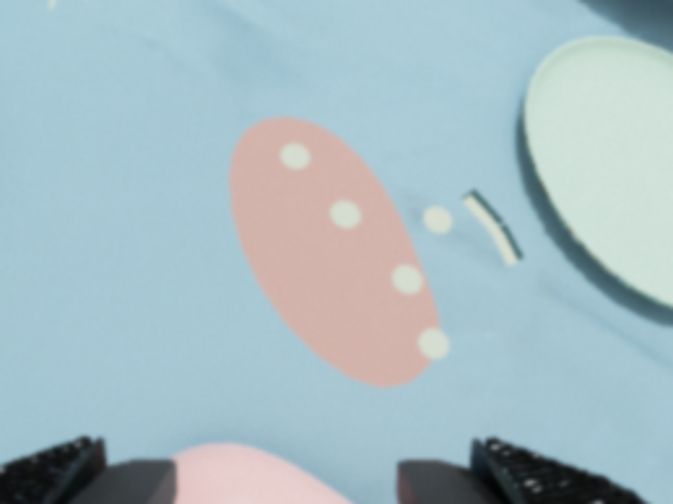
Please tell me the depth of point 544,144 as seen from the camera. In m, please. 0.291 meters
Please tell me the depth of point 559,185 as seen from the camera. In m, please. 0.284 meters
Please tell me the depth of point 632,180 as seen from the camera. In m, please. 0.296 meters
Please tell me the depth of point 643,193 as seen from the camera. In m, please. 0.294 meters
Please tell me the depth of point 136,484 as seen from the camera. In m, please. 0.135 meters
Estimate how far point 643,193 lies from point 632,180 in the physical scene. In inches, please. 0.3 inches
